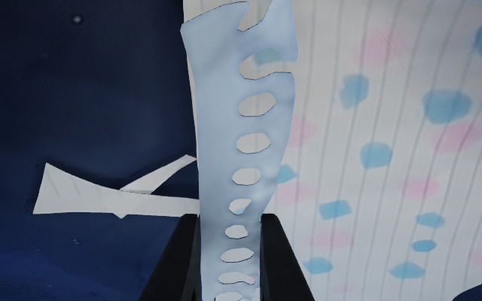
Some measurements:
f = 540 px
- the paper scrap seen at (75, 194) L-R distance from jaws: 5.8 cm left
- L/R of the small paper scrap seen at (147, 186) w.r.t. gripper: Left
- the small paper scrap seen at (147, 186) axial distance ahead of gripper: 5.7 cm
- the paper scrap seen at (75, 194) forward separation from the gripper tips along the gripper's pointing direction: 5.6 cm
